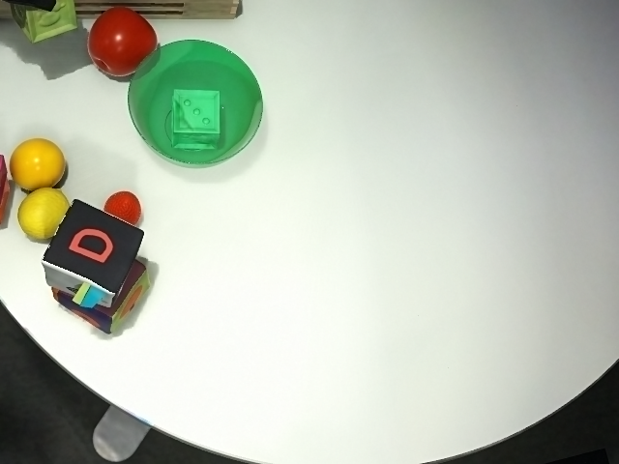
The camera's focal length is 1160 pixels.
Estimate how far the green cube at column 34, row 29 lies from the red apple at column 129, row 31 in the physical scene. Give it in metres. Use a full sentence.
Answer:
Going straight from the red apple at column 129, row 31 to the green cube at column 34, row 29 covers 0.14m.
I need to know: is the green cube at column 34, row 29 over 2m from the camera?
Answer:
No.
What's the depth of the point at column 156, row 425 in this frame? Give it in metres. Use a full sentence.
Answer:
The z-distance from the camera to the point at column 156, row 425 is 1.29m.
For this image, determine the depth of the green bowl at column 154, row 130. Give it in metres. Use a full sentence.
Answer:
Relative to the camera, the green bowl at column 154, row 130 sits at a depth of 1.38m.
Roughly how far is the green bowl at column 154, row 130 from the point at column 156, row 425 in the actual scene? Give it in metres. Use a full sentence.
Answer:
The green bowl at column 154, row 130 and the point at column 156, row 425 are 0.35m apart.
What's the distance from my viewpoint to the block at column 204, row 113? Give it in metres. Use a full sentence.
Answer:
The scene depth at the block at column 204, row 113 is 1.35m.
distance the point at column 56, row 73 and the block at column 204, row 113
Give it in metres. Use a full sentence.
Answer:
Measured point to point, the point at column 56, row 73 and the block at column 204, row 113 are 0.19m apart.
